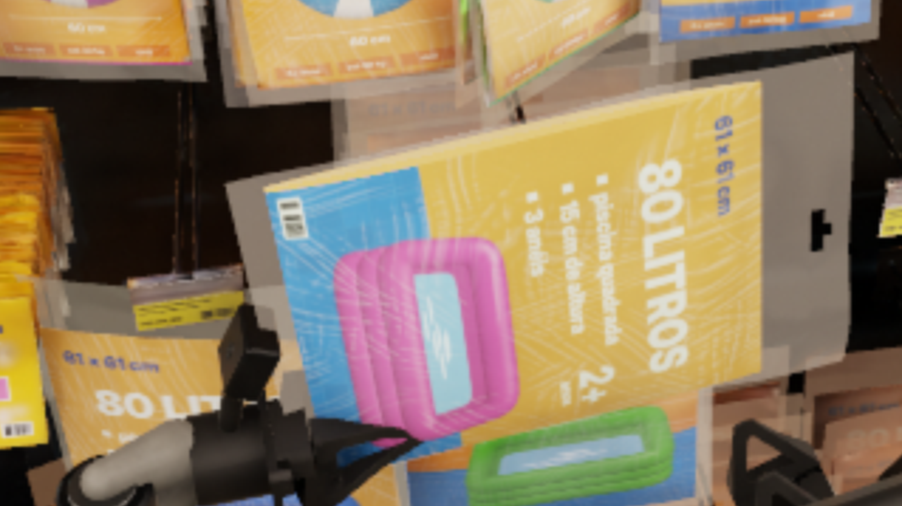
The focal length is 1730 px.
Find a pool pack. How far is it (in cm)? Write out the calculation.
Location: (615, 292)
Opposite edges: (277, 331), (850, 202)
Size in pixels = √((850 − 277)² + (331 − 202)²) = 587 px
Physical size ≈ 34.7 cm
Depth = focal length × physical size ÷ size in pixels = 1730 × 34.7 ÷ 587 = 102.3 cm
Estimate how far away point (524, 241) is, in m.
0.984
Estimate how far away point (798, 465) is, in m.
1.236
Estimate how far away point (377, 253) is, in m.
0.970
